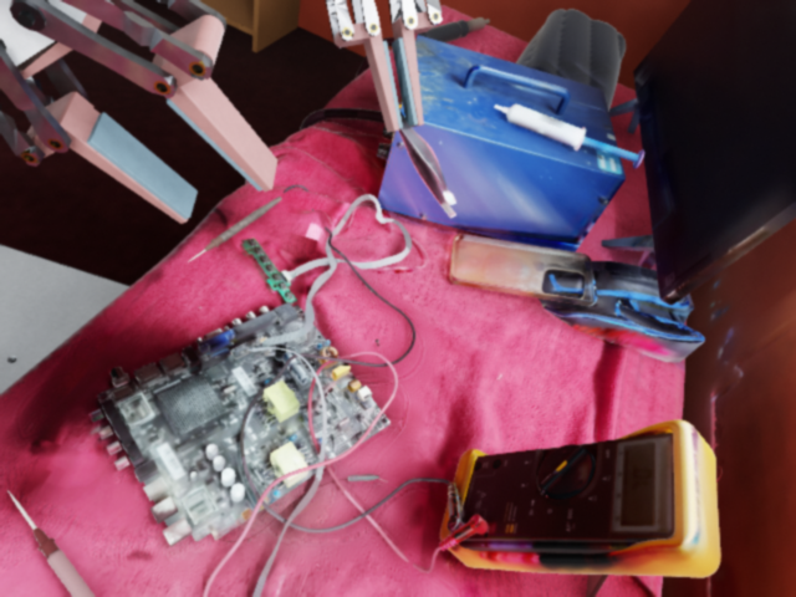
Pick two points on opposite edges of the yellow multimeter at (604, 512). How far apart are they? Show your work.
Real size ≈ 18.5 cm
Endpoints: (440, 536), (717, 496)
Size in pixels = √((717 - 440)² + (536 - 496)²) = 280 px
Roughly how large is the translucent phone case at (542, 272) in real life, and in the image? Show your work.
Real size ≈ 16.6 cm
Endpoints: (451, 257), (594, 281)
Size in pixels = √((594 - 451)² + (281 - 257)²) = 145 px
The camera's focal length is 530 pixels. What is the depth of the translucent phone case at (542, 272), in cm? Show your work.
Distance from the camera = focal length × real size / size in pixels = 530 × 16.6 / 145 = 60.7 cm
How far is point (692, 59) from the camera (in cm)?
73.6
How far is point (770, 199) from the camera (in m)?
0.47
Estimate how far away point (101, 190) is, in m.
1.54
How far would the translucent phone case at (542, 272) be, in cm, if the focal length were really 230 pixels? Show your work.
Distance from the camera = focal length × real size / size in pixels = 230 × 16.6 / 145 = 26.3 cm
